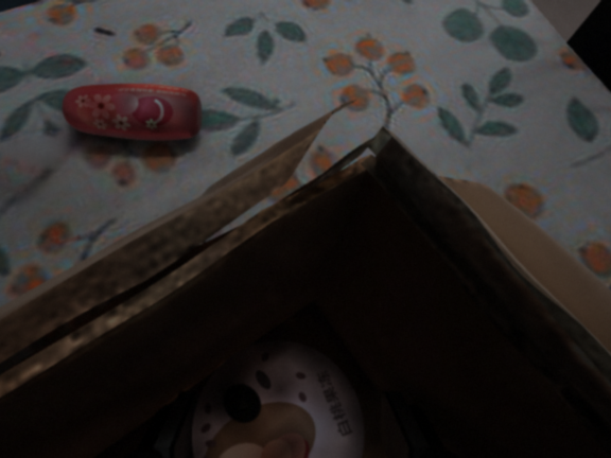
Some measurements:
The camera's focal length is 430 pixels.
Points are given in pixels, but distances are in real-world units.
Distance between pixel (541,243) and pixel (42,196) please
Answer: 10.7 in
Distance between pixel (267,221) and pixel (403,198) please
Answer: 1.4 in
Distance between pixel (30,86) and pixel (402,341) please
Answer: 11.5 in
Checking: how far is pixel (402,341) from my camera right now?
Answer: 5.7 in
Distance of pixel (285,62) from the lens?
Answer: 11.9 in
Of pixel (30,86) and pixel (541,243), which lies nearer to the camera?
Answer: pixel (541,243)
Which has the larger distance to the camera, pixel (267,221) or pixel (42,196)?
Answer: pixel (42,196)
